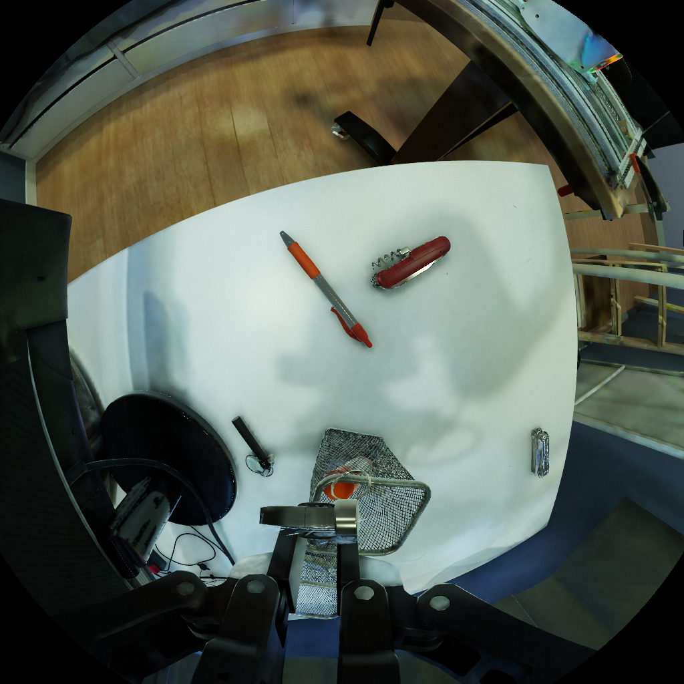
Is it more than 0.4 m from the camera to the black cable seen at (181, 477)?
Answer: No
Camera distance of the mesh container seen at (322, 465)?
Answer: The camera is 0.229 m from the mesh container seen at (322, 465).
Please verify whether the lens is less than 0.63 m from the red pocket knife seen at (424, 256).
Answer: Yes
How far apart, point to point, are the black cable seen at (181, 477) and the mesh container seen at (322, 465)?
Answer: Best guess: 0.168 m.
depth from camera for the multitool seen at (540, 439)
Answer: 0.320 m, roughly.
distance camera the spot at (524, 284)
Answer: Depth: 0.295 m.
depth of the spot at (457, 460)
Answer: Roughly 0.332 m.
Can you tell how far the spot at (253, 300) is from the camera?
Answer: 0.259 m.
